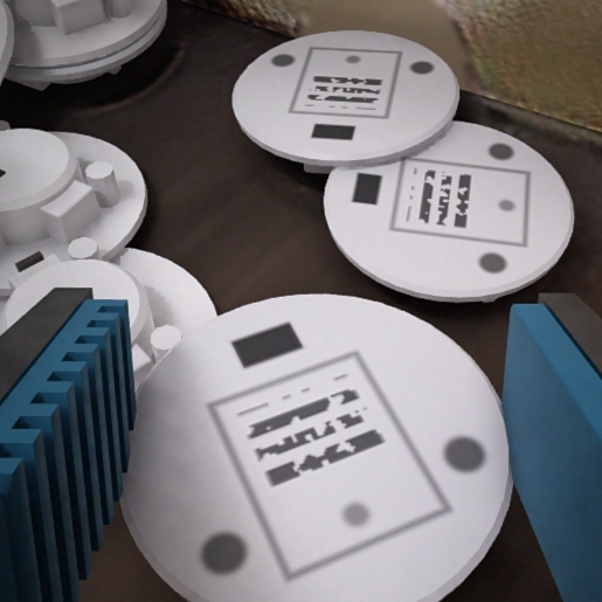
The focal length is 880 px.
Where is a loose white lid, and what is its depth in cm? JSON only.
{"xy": [341, 92], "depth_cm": 15.0}
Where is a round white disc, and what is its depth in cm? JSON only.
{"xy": [241, 496], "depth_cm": 8.3}
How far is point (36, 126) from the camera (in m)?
0.16
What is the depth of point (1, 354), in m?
0.07
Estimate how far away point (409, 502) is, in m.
0.08
